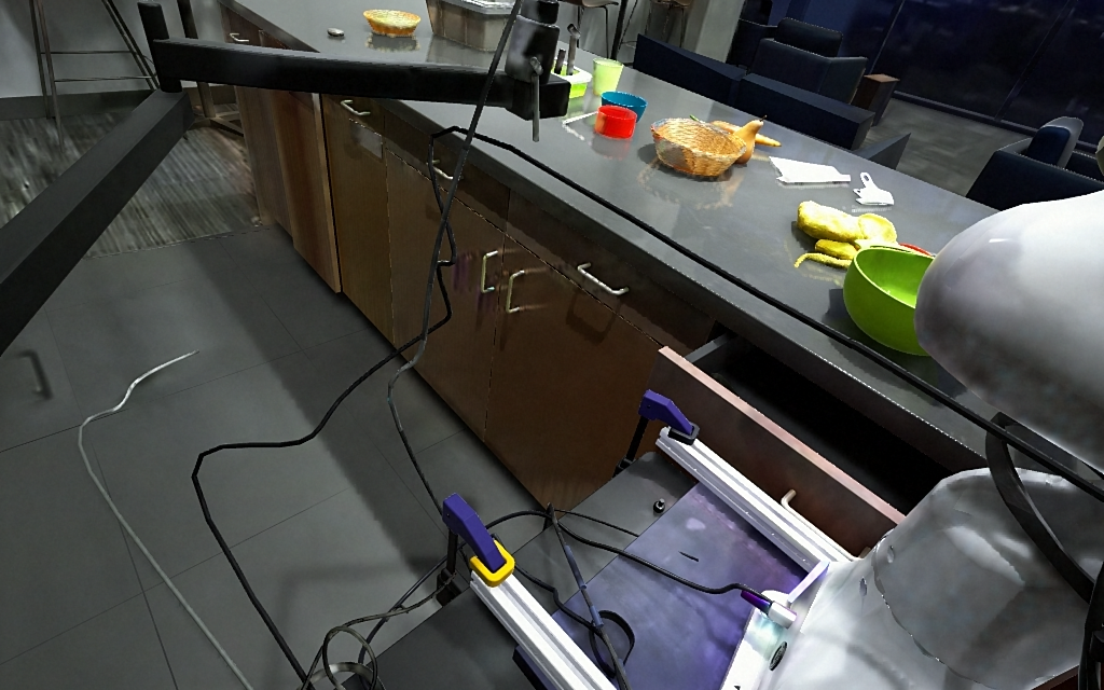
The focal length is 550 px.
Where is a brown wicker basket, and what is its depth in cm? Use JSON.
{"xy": [689, 141], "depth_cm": 128.5}
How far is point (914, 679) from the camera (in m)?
0.35
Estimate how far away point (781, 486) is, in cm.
67.6
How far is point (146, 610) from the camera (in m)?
1.20
